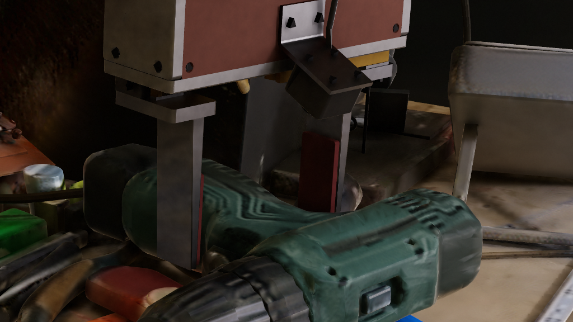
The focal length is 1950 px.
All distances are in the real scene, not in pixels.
Next, the distance between point [18, 102] and point [84, 311].
Answer:
214 mm
How far is point [528, 105] from where the picture was taken?
Answer:
1037 mm
Say the depth of point [66, 136].
Answer:
1097 mm
what is distance of point [84, 311] to the camera
Answer:
923 mm
From this vantage point, how far off is point [176, 136]?
Answer:
846 mm
If I'm looking through this camera, how far away is point [497, 258]?
Answer:
1027 mm
Compute the depth of point [88, 31] in camera coordinates.
Answer:
1074 mm
